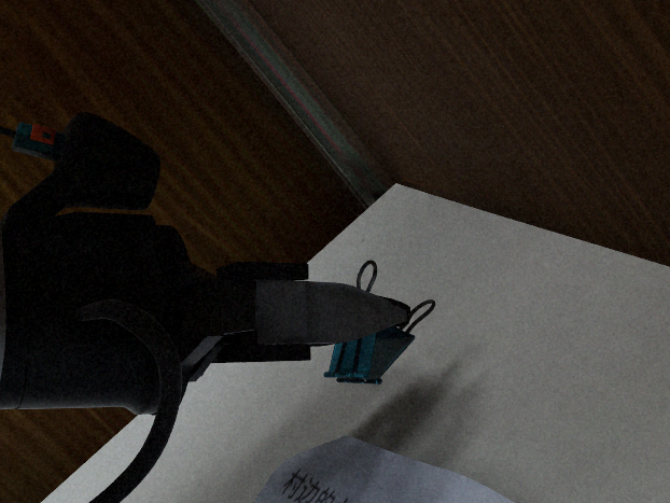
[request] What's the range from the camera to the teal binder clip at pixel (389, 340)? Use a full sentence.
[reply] As far as I can tell, the teal binder clip at pixel (389, 340) is 428 millimetres from the camera.
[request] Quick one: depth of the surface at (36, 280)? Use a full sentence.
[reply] The surface at (36, 280) is at a depth of 325 millimetres.
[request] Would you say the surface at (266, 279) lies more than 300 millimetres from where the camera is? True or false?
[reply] True
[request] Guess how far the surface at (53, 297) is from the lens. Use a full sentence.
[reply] The distance from the camera to the surface at (53, 297) is 326 millimetres.
